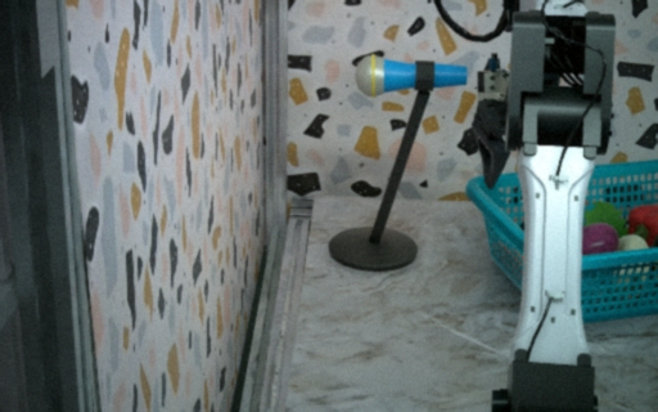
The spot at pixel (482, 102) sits 1.34 m from the camera.
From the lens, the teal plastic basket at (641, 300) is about 1.37 m away.
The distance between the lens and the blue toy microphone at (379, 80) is 1.34 m.
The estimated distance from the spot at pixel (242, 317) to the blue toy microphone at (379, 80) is 0.36 m.
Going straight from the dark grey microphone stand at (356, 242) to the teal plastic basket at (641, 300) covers 0.38 m.
